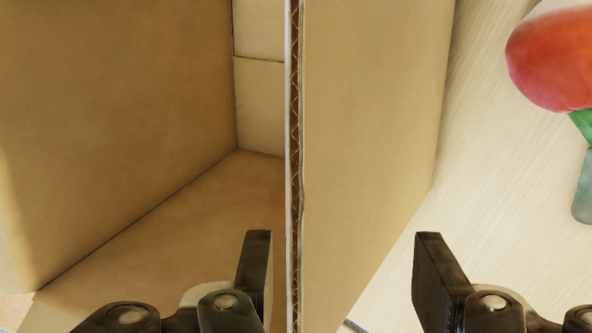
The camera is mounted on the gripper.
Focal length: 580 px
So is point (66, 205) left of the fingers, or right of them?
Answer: left
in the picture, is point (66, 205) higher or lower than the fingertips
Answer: higher
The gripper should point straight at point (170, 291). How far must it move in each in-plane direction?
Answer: 0.100 m to the left and 0.127 m down
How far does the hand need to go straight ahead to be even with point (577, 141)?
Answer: around 0.279 m
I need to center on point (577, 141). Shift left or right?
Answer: right
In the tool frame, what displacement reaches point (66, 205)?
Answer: 0.176 m to the left, 0.074 m down and 0.233 m forward
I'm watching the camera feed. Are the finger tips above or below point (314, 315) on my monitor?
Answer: above
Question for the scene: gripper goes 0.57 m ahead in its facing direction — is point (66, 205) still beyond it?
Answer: no
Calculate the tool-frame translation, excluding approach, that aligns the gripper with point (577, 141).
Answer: 0.203 m to the right and 0.039 m down
